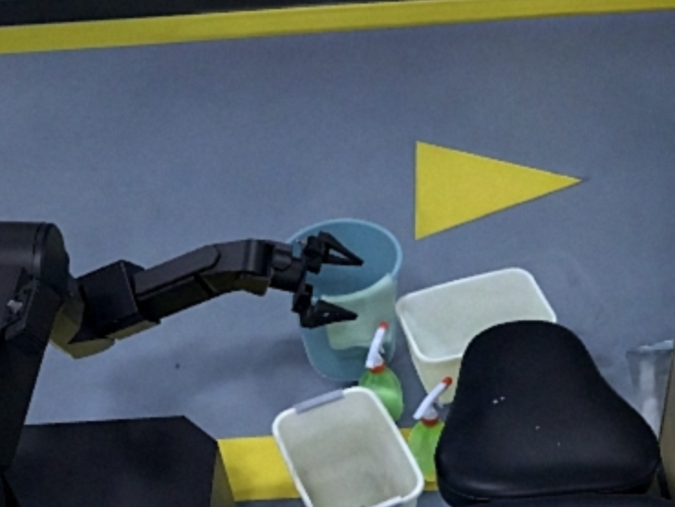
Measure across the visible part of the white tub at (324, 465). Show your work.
True size ~ 20.3 cm
Edges: (300, 497), (406, 444)
Size in the image = sqrt((406 - 300)**2 + (497 - 444)**2) = 119 px
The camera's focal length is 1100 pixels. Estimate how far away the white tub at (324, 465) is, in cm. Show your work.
Depth = focal length * true size / size in the image = 1100 * 20.3 / 119 = 187.6 cm
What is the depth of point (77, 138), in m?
2.832
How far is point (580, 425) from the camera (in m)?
1.495
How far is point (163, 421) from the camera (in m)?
1.824
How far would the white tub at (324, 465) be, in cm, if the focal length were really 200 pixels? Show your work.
Depth = focal length * true size / size in the image = 200 * 20.3 / 119 = 34.1 cm
